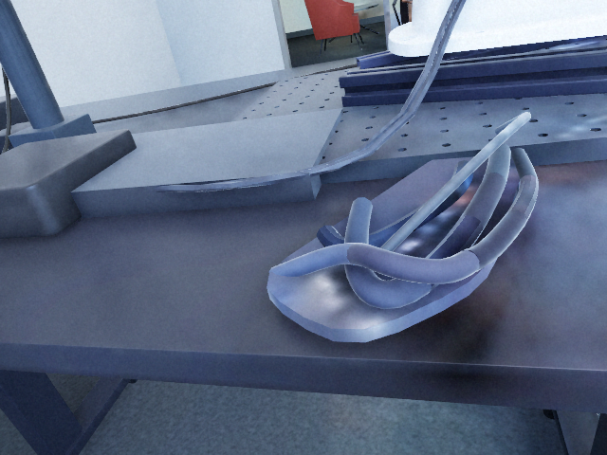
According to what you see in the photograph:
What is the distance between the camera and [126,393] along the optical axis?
116.4cm

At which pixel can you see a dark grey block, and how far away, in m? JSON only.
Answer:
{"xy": [36, 200], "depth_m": 0.274}

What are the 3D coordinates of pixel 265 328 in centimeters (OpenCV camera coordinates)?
(-1.5, 3.9, 16.6)

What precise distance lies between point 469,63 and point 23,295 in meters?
0.319

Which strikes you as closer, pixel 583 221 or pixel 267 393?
pixel 583 221

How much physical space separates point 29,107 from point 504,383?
0.496 meters

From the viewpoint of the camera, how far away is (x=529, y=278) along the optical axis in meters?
0.162

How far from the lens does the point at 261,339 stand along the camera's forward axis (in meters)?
0.161

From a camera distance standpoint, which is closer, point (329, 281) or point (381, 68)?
point (329, 281)

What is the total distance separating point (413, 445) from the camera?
2.933 feet

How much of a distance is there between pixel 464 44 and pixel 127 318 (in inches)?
10.62

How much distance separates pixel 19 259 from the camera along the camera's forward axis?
0.874ft

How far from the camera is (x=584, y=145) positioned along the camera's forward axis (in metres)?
0.226

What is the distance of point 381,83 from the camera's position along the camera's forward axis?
0.346 meters

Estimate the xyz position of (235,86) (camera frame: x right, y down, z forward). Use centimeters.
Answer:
(-10.3, -21.4, 65.5)

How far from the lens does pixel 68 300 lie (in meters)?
0.212

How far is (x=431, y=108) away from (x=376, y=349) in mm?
230

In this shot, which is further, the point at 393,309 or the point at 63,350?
the point at 63,350
